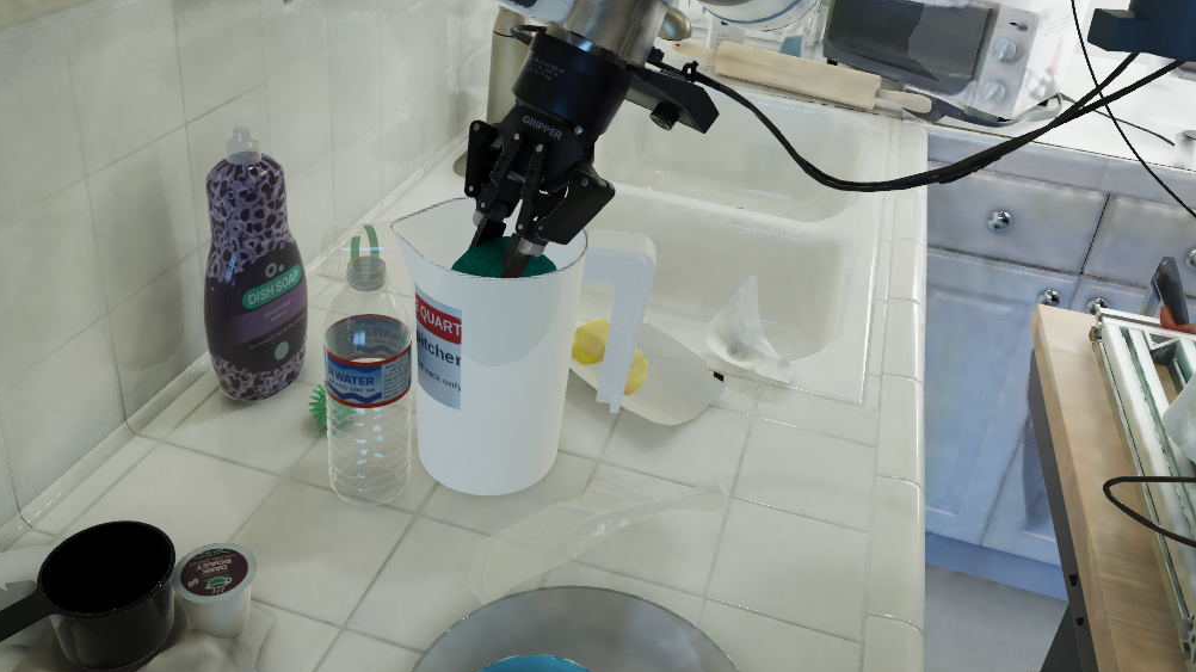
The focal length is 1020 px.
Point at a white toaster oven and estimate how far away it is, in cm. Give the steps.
Position in the image: (957, 24)
Edge pixels: (829, 5), (1068, 64)
Apparent size = sqrt((1068 - 829)^2 + (64 - 5)^2) = 246 px
Physical size ≈ 40.8 cm
Distance = focal length * physical size / apparent size = 1020 * 40.8 / 246 = 169.2 cm
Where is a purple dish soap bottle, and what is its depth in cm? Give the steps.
Position in the image: (273, 285)
Edge pixels: (206, 263), (304, 263)
Apparent size = 304 - 206 = 98 px
Physical size ≈ 8.4 cm
Distance = focal length * physical size / apparent size = 1020 * 8.4 / 98 = 87.4 cm
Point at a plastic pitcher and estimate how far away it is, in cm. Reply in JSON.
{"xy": [481, 412], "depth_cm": 75.2}
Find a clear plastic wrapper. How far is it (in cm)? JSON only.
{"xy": [596, 512], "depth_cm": 78.5}
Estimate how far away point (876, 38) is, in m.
1.748
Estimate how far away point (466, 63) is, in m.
1.363
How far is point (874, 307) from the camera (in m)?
1.113
